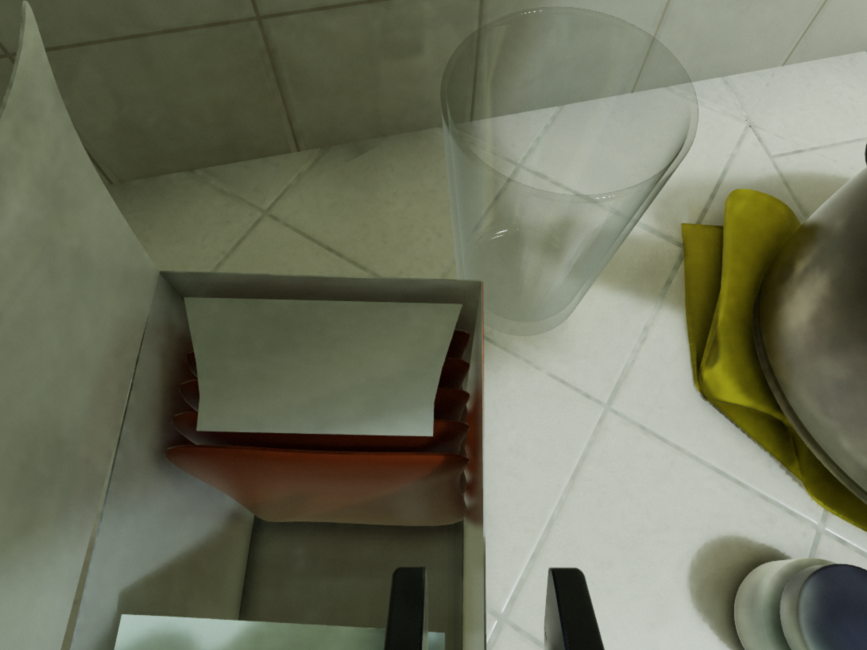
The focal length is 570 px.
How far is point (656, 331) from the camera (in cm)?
30.4
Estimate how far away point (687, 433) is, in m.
0.281
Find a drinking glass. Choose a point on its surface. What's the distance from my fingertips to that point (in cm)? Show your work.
Where the fingertips would meet: pixel (485, 603), depth ≈ 12.1 cm
Drinking glass: pixel (558, 111), depth ≈ 24.8 cm
Ahead = object depth − fingertip depth = 24.8 − 12.1 = 12.7 cm
Right of the fingertips ≈ 3.9 cm
Down from the fingertips ≈ -15.1 cm
Straight-line distance = √(ahead² + right² + down²) = √(12.7² + 3.9² + (-15.1)²) = 20.1 cm
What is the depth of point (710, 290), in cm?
31.2
